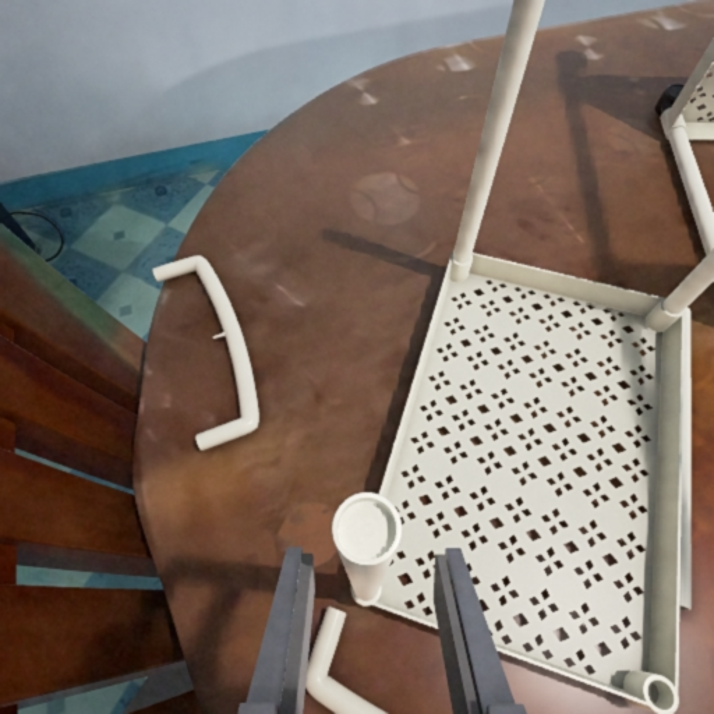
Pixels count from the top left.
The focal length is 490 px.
Input: How far away from the viewer does the white rod seen at <364, 547> sit, in centimeters? Format: JSON
Output: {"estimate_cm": 11.0}
Input: Could you check if the point at <381, 508> is closer to the camera than 30 cm? Format: JSON
Output: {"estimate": true}
Input: Say the depth of the point at <294, 571>. Measure in centimeters. Format: JSON
Output: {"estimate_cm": 12.3}
Input: Straight-line distance, the point at <156, 434> to the white rod seen at <364, 547>, in centimeters? Format: JSON
Output: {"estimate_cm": 32.9}
Input: What's the z-distance of the point at <240, 236> from the camera, in centimeters? Format: JSON
Output: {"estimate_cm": 49.3}
